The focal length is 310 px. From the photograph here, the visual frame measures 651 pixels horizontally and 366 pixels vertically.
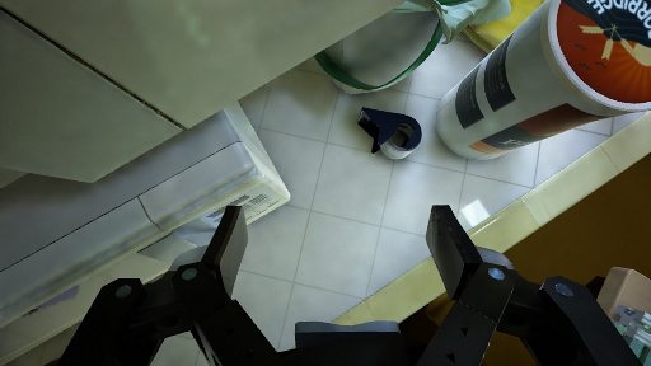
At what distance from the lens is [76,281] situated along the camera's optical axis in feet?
0.736

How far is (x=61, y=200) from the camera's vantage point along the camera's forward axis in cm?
21.7

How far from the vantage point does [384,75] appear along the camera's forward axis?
440 millimetres

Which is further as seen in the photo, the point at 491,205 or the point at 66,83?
the point at 491,205

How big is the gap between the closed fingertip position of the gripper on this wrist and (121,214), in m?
0.156

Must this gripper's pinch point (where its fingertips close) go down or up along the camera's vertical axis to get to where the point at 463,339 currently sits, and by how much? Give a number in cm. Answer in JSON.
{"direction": "down", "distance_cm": 3.0}

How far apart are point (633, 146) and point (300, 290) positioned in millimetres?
559

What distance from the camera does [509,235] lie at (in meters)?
0.470

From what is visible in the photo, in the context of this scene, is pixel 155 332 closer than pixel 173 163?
Yes

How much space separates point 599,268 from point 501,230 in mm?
1307

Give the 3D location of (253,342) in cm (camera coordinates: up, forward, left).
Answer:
(-4.0, 7.9, 1.8)

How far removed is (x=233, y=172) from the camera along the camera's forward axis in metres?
0.220

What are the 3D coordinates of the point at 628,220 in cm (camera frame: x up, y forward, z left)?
(-16.5, 138.1, -133.2)

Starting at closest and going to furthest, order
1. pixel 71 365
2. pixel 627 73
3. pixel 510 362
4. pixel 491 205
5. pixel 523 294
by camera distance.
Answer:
pixel 71 365 < pixel 523 294 < pixel 627 73 < pixel 491 205 < pixel 510 362

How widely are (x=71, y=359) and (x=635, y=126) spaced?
70.0 centimetres

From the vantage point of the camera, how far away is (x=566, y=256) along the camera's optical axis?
1359mm

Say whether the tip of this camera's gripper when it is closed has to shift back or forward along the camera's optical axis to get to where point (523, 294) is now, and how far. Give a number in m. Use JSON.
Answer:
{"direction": "back", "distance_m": 0.056}

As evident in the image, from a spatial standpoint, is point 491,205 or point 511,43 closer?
point 511,43

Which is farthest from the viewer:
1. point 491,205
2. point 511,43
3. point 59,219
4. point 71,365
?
point 491,205

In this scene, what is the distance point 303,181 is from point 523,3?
0.432m

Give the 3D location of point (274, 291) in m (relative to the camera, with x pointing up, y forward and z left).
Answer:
(-0.159, 0.459, 0.075)

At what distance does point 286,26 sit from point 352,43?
257 millimetres

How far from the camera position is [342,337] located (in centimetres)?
9.0

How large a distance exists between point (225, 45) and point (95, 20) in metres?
0.040

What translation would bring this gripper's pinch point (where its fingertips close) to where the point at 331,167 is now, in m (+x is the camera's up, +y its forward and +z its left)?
(0.034, 0.325, -0.004)

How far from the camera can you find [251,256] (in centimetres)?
46.6

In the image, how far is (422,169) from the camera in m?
0.484
